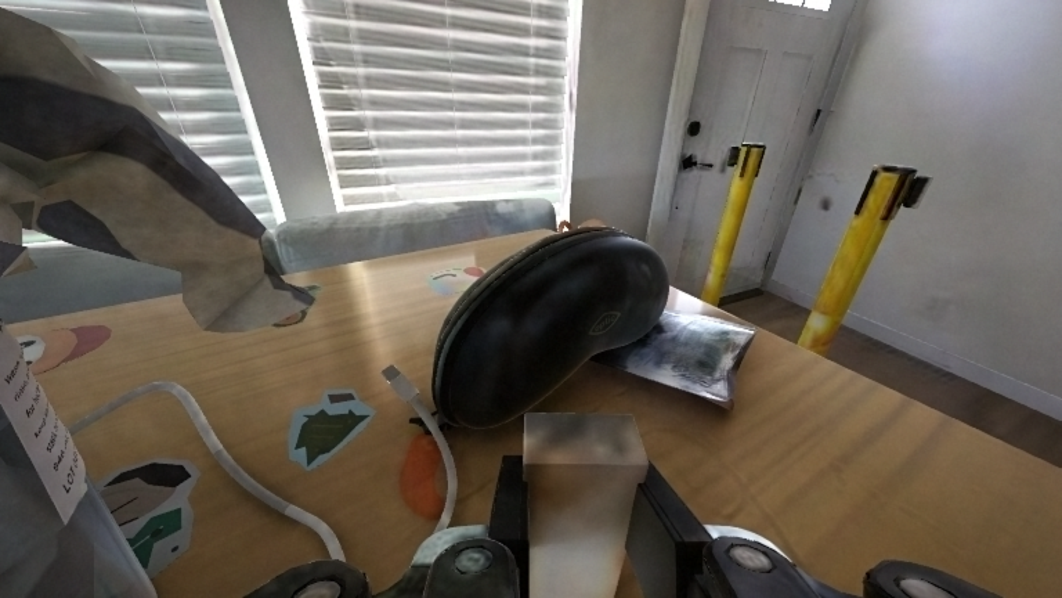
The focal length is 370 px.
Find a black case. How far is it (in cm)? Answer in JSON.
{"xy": [488, 367], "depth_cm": 15.6}
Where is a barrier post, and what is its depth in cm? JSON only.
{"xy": [880, 201], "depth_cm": 74.9}
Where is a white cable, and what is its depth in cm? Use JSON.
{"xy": [130, 396], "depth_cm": 15.8}
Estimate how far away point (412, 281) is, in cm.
33.2
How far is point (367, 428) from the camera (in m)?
0.18
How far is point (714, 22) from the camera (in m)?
1.46
